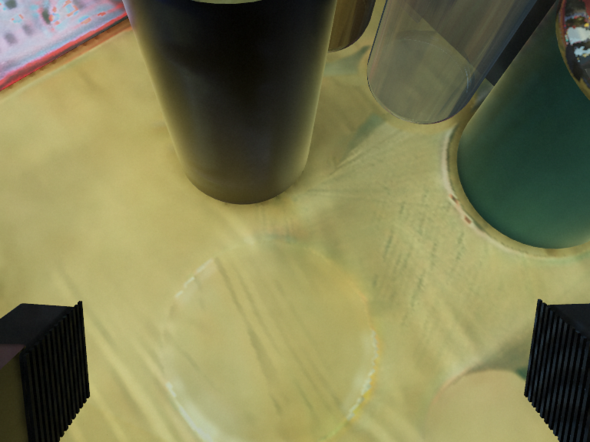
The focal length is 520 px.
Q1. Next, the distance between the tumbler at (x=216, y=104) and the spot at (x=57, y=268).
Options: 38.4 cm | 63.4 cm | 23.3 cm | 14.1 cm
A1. 14.1 cm

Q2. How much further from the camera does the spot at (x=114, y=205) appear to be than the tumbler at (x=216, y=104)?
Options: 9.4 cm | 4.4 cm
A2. 9.4 cm

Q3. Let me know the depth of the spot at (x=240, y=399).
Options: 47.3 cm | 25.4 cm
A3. 25.4 cm

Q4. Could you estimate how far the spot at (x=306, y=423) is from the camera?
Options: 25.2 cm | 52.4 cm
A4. 25.2 cm

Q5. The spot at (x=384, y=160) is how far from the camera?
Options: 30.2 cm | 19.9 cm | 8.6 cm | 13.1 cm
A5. 30.2 cm

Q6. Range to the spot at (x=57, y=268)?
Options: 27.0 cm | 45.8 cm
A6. 27.0 cm

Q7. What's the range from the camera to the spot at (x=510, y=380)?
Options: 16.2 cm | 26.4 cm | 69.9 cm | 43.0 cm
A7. 26.4 cm

